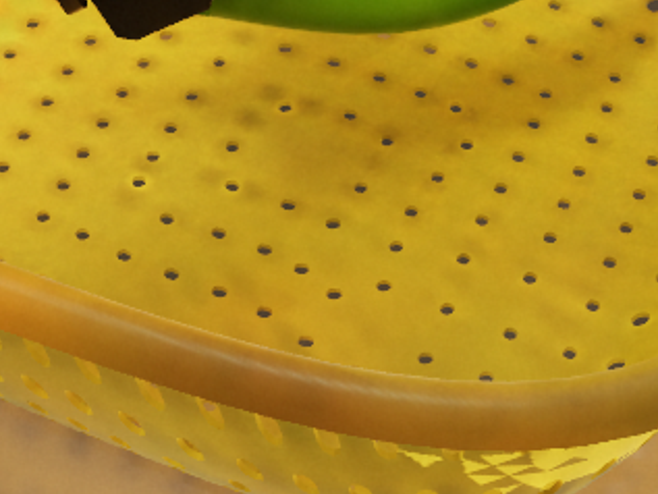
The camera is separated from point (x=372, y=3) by 0.411 m.
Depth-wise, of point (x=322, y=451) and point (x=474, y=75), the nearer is point (x=322, y=451).
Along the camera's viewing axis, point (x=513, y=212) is 0.454 m out.
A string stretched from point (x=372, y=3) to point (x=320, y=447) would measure 0.093 m.
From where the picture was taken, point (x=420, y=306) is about 0.438 m away.
